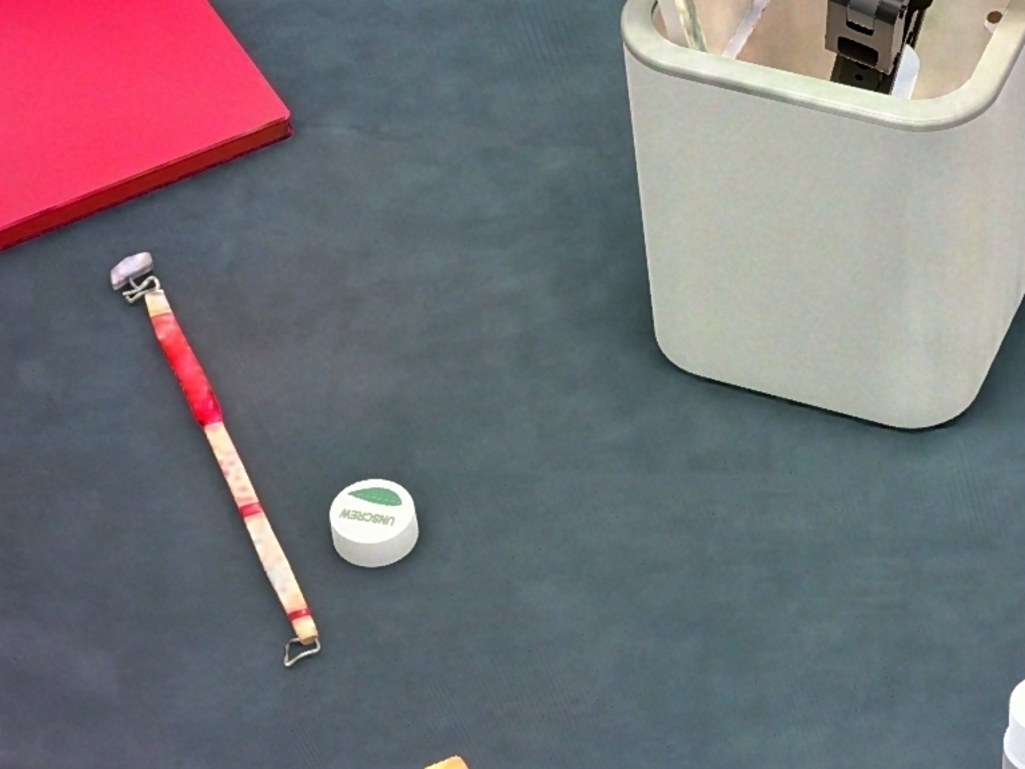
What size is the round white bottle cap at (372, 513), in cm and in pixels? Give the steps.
Actual size ≈ 3.3 cm
Edge pixels: (367, 480), (380, 565)
Apparent size = √((380 - 367)² + (565 - 480)²) = 86 px
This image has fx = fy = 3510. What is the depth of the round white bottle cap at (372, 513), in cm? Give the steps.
Distance from the camera = focal length × actual size / apparent size = 3510 × 3.3 / 86 = 134.7 cm
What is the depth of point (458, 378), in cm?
132.9
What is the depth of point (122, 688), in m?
1.23
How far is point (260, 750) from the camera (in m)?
1.21
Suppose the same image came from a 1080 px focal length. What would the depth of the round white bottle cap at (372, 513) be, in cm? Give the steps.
Distance from the camera = focal length × actual size / apparent size = 1080 × 3.3 / 86 = 41.4 cm
